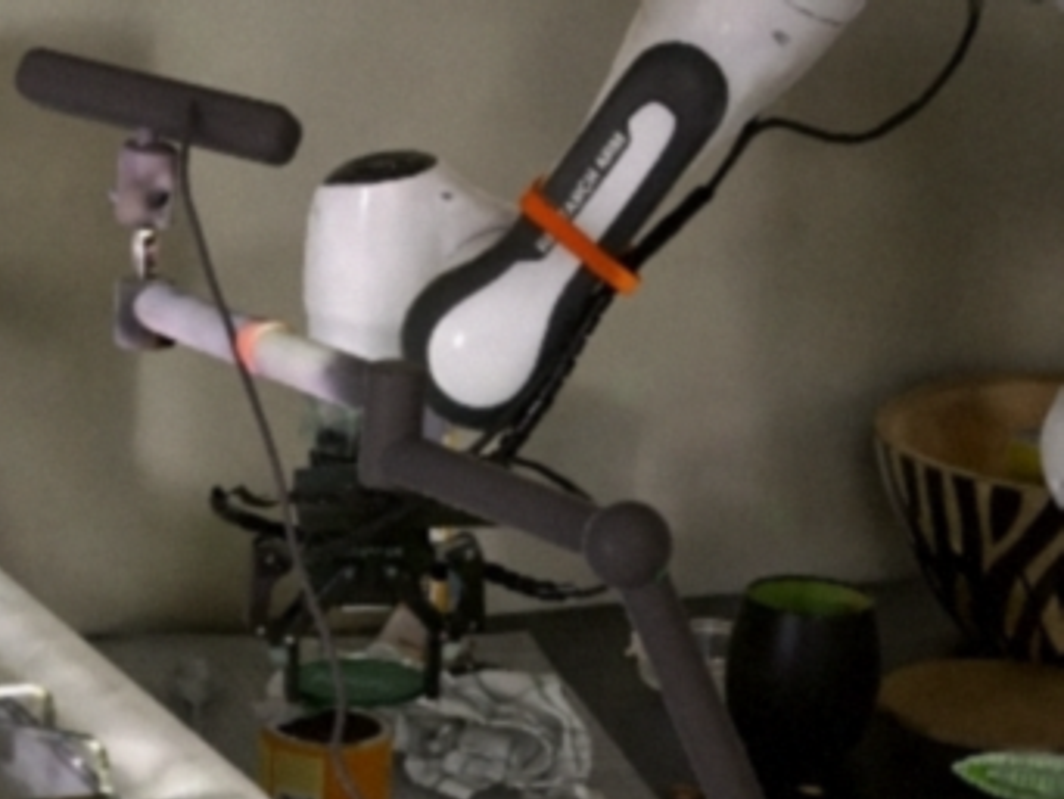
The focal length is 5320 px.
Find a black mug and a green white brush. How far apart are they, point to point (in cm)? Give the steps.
Black mug: pixel (832, 682), depth: about 348.4 cm
Green white brush: pixel (1040, 791), depth: about 343.9 cm
Gap in the image plane: about 14.6 cm
Depth gap = 348.4 - 343.9 = 4.5 cm
Distance = sqrt(gap in the image plane^2 + depth gap^2) = sqrt(14.6^2 + 4.5^2) = 15.3 cm
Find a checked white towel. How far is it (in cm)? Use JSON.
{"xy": [483, 747], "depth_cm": 344.8}
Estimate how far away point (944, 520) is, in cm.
368.3
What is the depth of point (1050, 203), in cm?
387.1
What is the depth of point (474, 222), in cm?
317.6
